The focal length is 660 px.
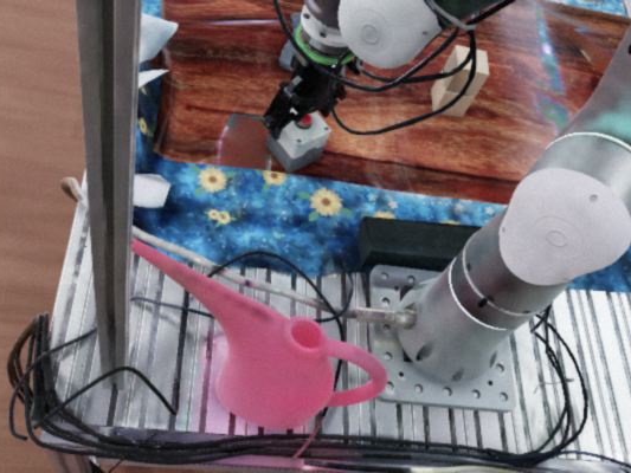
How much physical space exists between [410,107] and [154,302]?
0.630 meters

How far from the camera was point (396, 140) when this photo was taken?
1223mm

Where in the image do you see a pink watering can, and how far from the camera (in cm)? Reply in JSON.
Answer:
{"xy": [279, 377], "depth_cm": 76.0}

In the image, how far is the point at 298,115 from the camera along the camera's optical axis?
3.330ft

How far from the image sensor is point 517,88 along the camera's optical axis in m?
1.374

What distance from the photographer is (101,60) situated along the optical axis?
375 millimetres

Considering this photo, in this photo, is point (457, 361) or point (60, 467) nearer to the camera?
point (457, 361)

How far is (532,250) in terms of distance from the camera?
0.700 meters

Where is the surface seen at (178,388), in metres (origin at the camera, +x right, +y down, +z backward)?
(-0.185, 0.205, -0.886)

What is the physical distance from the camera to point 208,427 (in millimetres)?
886

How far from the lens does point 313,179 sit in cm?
113.5

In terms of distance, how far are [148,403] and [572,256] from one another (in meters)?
0.567

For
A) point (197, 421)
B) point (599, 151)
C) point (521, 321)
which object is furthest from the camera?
point (197, 421)

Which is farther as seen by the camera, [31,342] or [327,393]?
[31,342]

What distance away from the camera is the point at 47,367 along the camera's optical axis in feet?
2.854

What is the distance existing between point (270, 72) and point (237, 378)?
64.5 cm

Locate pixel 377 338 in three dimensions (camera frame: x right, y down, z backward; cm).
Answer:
(9.2, 15.4, -99.2)

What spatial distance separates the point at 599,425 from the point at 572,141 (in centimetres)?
54.8
